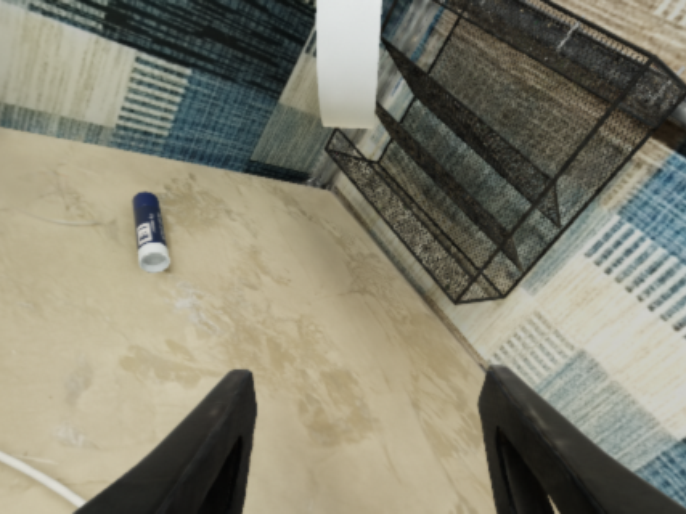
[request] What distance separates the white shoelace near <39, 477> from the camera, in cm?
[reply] 23.8
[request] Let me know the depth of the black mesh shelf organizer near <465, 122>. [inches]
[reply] 20.8
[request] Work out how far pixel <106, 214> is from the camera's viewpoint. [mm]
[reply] 432
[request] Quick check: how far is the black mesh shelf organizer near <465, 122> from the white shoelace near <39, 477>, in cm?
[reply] 51.3
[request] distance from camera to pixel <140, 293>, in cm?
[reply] 37.7
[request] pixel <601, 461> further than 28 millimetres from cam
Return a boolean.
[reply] True
